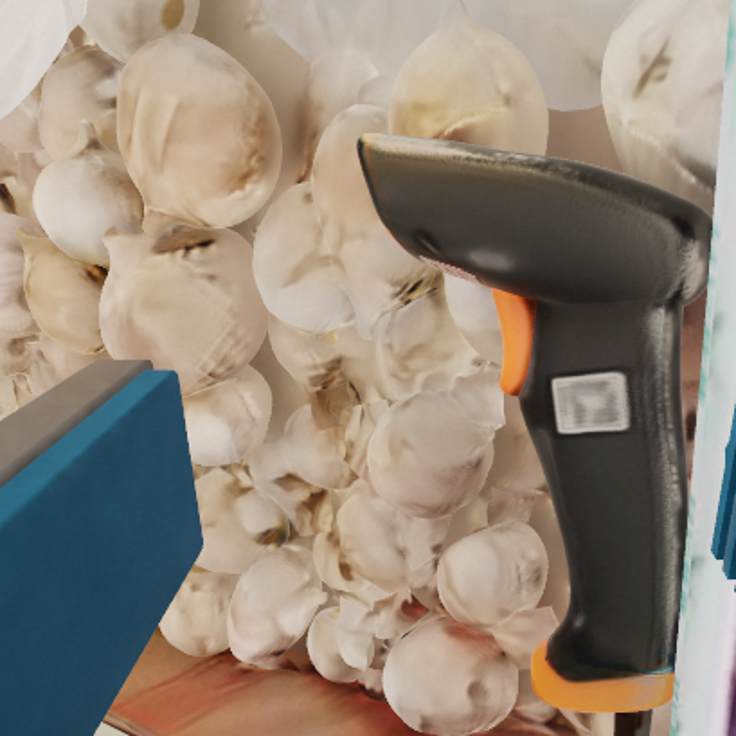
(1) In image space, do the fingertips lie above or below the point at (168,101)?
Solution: below
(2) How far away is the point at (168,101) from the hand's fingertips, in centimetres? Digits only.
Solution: 24.0
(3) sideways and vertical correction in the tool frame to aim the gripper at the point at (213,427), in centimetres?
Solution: 9.8 left; 7.9 down
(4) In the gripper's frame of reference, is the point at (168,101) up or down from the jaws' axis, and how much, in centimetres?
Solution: 3.9 up
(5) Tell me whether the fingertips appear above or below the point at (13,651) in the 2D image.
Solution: above
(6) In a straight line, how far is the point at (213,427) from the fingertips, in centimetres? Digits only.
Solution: 24.6
